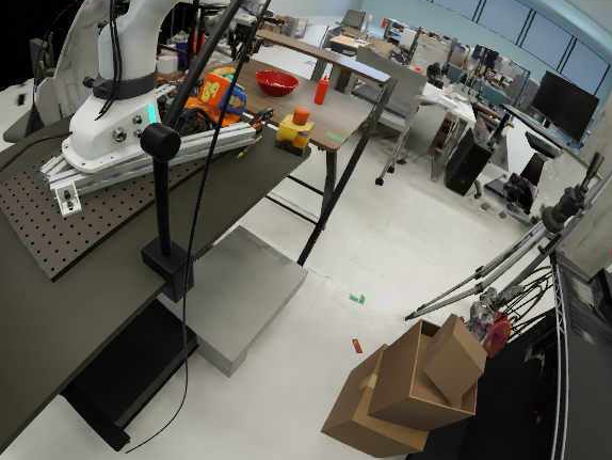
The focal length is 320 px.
Where along the depth axis is the yellow emergency stop box at (289, 129), counting from the camera? about 70.9 centimetres
Find which of point (221, 254) and point (170, 335) lies farther from the camera. point (221, 254)
Which is the far one, point (228, 307) or point (112, 125)? point (228, 307)
